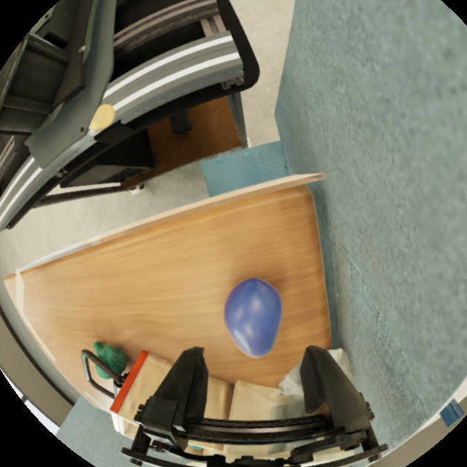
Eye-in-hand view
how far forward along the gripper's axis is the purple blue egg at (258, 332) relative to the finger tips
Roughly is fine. 0.02 metres
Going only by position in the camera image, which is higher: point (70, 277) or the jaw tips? point (70, 277)
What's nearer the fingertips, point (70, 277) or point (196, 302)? point (196, 302)
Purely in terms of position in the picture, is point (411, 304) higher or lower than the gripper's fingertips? higher
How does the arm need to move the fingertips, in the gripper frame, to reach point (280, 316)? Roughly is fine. 0.02 metres to the right, 0.01 metres up and 0.03 metres forward
